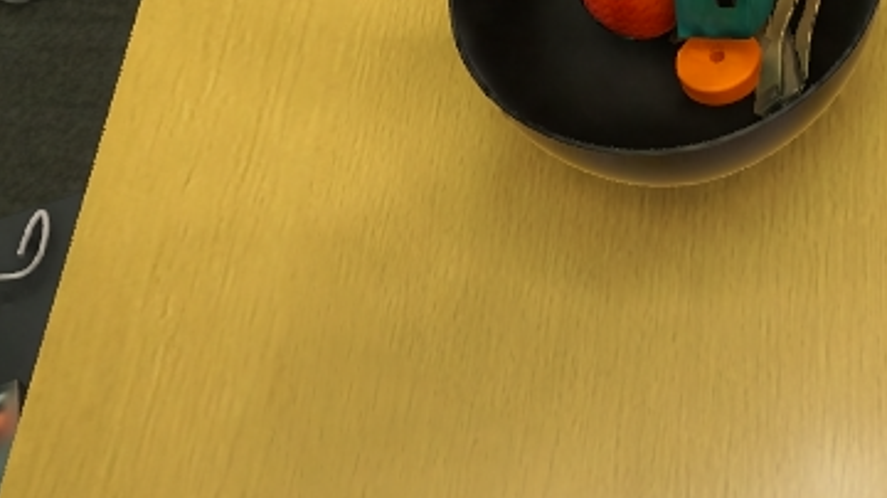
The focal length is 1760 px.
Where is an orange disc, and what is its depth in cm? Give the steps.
Pixel: (728, 65)
Edges: (677, 71), (758, 71)
Apparent size = 758 - 677 = 81 px
Real size ~ 3.3 cm
Depth = focal length * real size / apparent size = 1760 * 3.3 / 81 = 71.7 cm
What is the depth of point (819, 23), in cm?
71.1
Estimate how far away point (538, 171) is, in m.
0.713
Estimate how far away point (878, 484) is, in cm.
60.6
